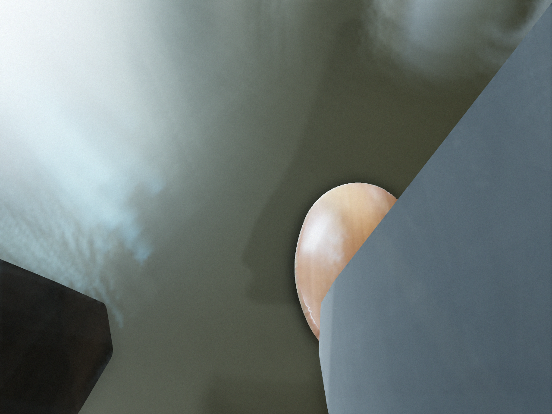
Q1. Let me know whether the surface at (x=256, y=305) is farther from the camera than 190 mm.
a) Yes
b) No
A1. b

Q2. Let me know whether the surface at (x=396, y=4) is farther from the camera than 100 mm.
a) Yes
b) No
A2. a

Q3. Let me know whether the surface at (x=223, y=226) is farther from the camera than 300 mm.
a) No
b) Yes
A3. a

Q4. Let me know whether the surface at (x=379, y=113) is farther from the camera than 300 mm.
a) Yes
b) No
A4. b

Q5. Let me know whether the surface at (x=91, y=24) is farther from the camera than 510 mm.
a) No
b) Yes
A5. a

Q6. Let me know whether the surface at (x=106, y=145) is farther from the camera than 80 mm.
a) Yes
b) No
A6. a

